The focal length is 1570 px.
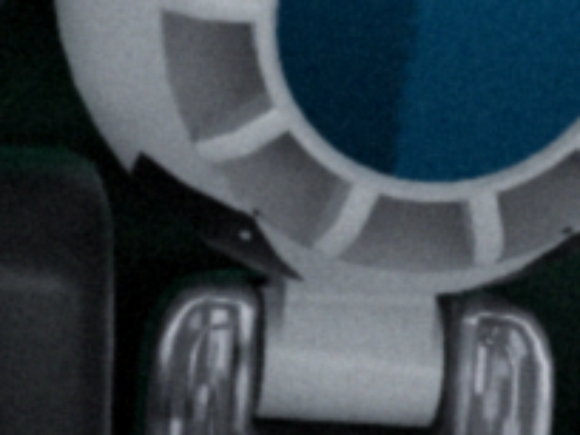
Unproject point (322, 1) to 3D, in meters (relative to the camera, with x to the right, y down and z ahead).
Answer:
(0.003, -0.017, 0.129)

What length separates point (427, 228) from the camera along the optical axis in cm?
14.2

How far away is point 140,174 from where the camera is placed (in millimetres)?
145

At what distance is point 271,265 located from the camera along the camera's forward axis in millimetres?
146

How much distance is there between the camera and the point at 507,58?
132mm

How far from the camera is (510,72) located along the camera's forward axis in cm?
13.3

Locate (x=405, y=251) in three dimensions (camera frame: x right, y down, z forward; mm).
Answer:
(10, 3, 142)

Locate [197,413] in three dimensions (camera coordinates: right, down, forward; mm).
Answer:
(-9, 20, 160)

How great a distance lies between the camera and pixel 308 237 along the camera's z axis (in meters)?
0.141

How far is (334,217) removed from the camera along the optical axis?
5.39 inches

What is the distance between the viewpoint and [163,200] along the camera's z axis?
0.146 m

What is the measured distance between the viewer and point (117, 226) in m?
0.185
